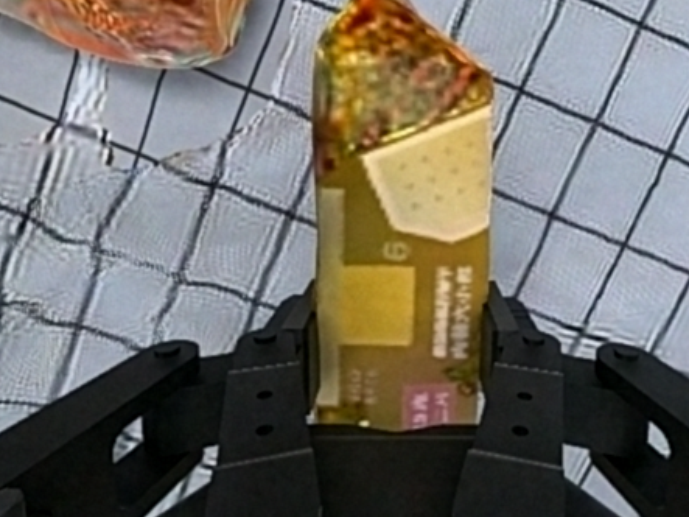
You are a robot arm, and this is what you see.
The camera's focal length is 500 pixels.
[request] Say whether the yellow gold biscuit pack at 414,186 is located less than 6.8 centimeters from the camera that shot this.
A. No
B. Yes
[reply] A
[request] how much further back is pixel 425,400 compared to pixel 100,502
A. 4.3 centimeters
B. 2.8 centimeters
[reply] A
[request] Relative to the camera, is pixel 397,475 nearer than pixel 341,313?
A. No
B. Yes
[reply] B
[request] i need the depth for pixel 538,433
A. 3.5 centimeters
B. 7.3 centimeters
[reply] B
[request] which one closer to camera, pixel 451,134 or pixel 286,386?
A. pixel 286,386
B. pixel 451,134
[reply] A
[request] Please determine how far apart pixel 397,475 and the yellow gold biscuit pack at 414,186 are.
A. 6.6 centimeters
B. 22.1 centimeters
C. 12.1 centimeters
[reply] A
